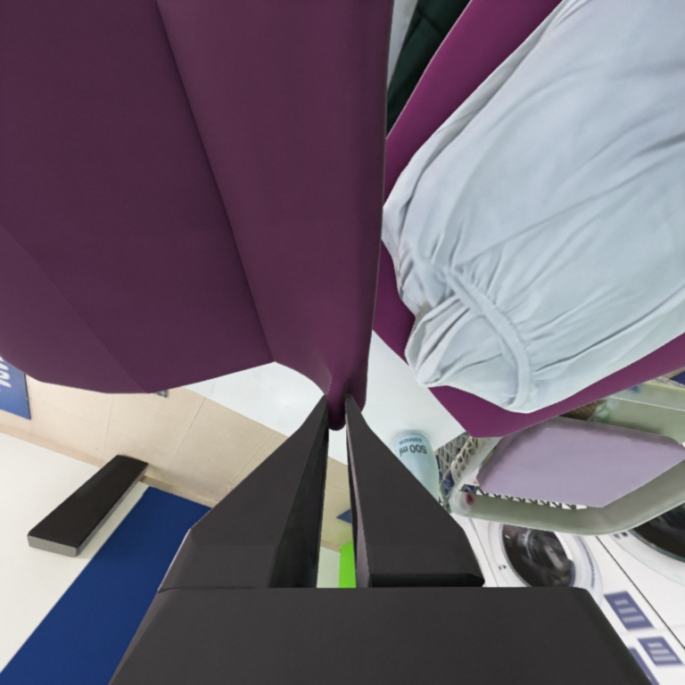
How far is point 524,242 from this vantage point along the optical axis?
0.14 m

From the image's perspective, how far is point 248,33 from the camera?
2.74 inches

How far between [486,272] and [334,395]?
0.14 metres

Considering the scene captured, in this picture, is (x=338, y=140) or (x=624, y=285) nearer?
(x=338, y=140)

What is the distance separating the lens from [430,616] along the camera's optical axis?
3.0cm

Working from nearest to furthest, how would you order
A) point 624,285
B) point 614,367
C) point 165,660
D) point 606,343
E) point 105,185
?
point 165,660
point 105,185
point 624,285
point 606,343
point 614,367

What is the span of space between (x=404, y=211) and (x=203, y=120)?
12.5cm

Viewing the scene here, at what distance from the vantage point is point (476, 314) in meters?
0.16

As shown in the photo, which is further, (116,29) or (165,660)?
(116,29)

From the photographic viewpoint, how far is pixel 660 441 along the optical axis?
48.7 cm

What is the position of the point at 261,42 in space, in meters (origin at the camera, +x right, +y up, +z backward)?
(-0.027, 0.100, -0.069)

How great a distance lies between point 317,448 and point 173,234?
14.6 centimetres

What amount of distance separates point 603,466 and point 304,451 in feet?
2.72

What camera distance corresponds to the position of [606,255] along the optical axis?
13.4cm

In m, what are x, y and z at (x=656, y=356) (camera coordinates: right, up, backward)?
(0.359, -0.016, -0.237)

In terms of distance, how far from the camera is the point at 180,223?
0.12 m

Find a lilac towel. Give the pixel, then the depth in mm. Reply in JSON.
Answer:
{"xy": [576, 457], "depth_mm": 492}

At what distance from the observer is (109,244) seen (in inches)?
4.62
